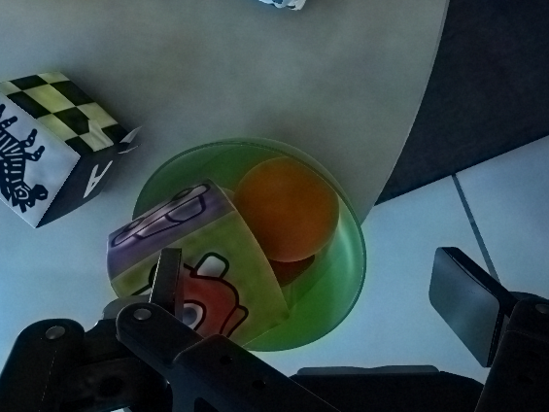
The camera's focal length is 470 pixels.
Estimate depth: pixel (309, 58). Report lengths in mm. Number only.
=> 323
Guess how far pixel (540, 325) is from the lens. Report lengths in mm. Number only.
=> 117
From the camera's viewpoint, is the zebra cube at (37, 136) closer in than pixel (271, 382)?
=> No
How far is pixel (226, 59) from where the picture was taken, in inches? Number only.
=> 13.1
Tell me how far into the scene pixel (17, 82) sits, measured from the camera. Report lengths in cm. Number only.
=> 30.7
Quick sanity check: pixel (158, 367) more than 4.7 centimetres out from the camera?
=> Yes
